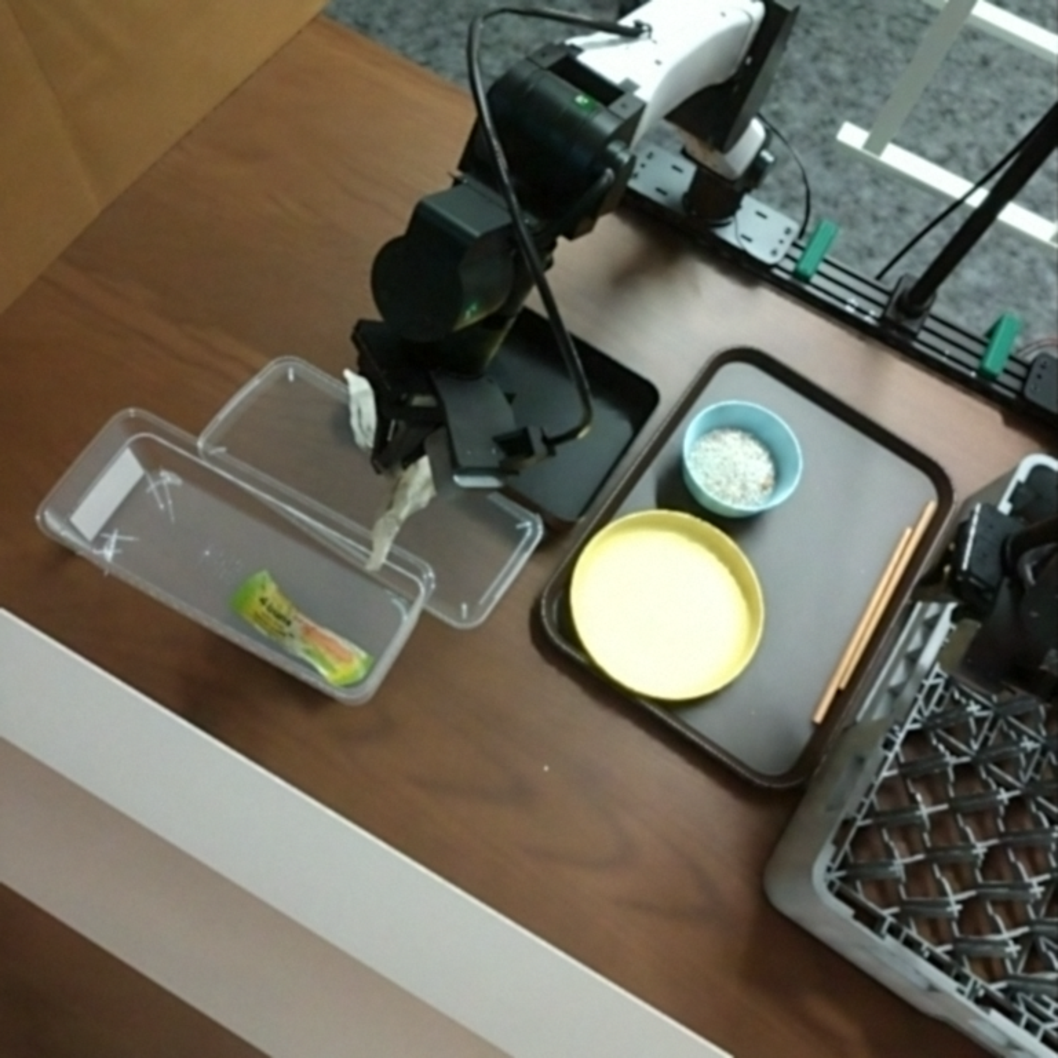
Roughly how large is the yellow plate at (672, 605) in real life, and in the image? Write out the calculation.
Physical span ≈ 18.8 cm
Edges: (596, 534), (736, 674)
Apparent span = √((736 − 596)² + (674 − 534)²) = 198 px
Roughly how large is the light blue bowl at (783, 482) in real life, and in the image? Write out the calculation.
Physical span ≈ 12.2 cm
Edges: (683, 459), (801, 459)
Apparent span = 801 − 683 = 118 px
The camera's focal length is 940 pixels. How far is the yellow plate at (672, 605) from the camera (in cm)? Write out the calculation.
Distance = focal length × physical span / apparent span = 940 × 18.8 / 198 = 89.3 cm
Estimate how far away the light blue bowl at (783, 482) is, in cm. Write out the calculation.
Distance = focal length × physical span / apparent span = 940 × 12.2 / 118 = 97.2 cm
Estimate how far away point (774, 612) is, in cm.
92.2
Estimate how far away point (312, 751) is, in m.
0.829
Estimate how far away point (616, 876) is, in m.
0.819
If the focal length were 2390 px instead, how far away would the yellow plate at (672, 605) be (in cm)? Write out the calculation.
Distance = focal length × physical span / apparent span = 2390 × 18.8 / 198 = 226.9 cm
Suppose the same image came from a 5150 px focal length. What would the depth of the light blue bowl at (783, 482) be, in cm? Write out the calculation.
Distance = focal length × physical span / apparent span = 5150 × 12.2 / 118 = 532.5 cm
